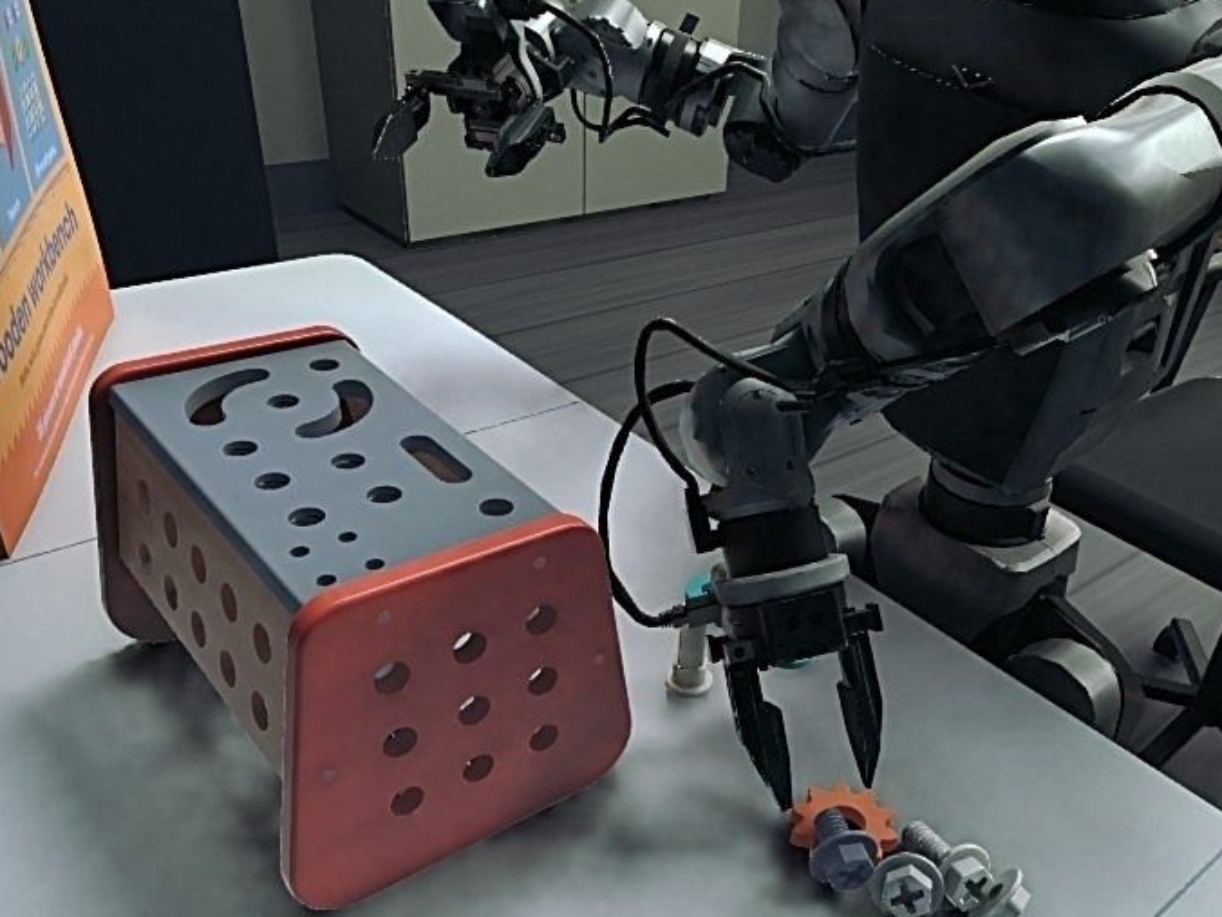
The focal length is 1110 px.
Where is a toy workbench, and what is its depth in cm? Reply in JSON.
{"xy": [297, 550], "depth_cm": 45.0}
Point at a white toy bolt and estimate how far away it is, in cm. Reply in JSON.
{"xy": [899, 892], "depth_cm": 50.9}
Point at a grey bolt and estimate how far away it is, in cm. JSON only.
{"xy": [845, 858], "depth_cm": 51.5}
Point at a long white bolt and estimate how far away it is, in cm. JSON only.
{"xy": [977, 881], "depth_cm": 51.6}
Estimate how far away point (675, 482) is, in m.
0.835
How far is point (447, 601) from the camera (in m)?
0.447
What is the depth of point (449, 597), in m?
0.446
